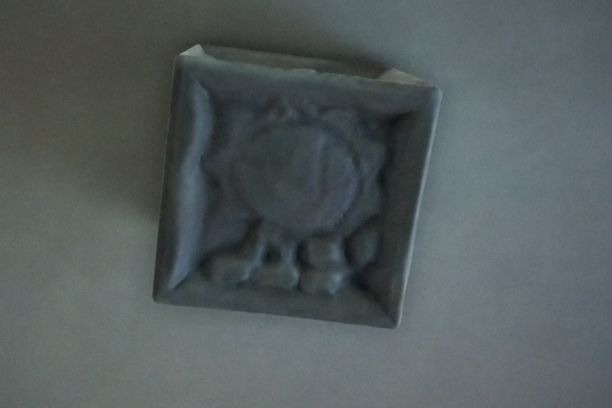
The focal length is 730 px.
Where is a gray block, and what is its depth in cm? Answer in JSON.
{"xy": [283, 191], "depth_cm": 15.3}
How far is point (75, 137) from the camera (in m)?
0.205
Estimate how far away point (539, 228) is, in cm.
21.1
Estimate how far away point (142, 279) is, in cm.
21.4
